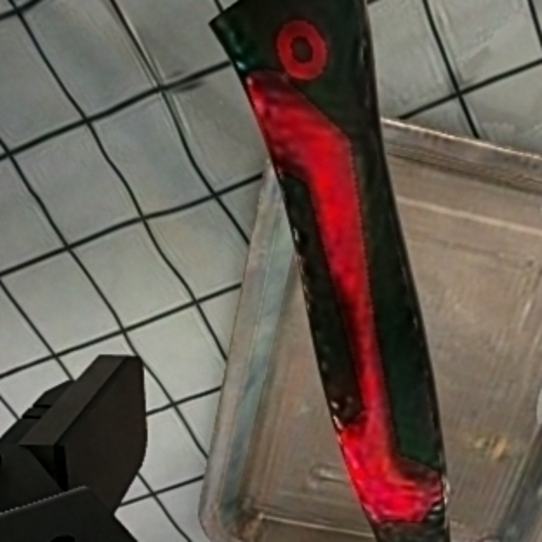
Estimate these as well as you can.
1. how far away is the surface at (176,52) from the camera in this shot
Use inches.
~12.5 inches
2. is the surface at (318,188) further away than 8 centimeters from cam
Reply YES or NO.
YES
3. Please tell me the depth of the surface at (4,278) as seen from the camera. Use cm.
~37.8 centimeters
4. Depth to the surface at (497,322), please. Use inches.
~14.0 inches
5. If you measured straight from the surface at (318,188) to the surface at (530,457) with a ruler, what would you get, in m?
~0.265 meters
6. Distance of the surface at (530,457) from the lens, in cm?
~38.9 centimeters
